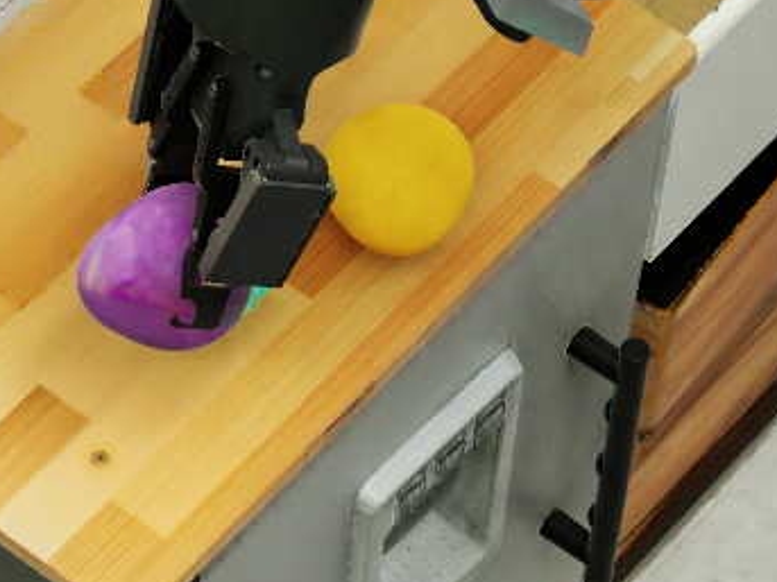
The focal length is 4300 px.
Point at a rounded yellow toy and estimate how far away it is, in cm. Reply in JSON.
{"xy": [381, 164], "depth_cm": 182.3}
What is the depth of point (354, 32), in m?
1.61
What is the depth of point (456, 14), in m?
1.93
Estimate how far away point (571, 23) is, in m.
1.60
